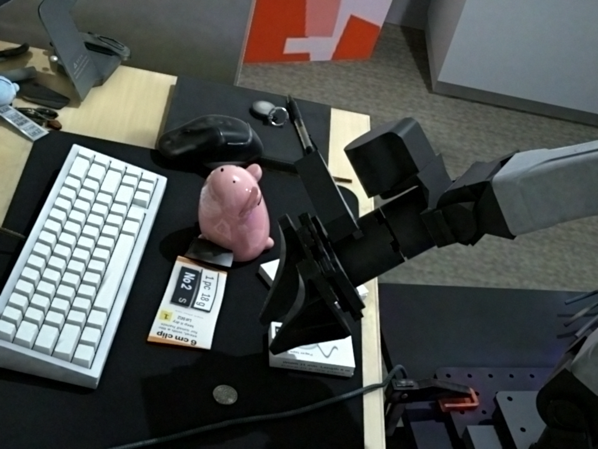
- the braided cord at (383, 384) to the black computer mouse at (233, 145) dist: 36 cm
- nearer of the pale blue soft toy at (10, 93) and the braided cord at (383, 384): the braided cord
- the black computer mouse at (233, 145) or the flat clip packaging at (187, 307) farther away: the black computer mouse
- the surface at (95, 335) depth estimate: 102 cm
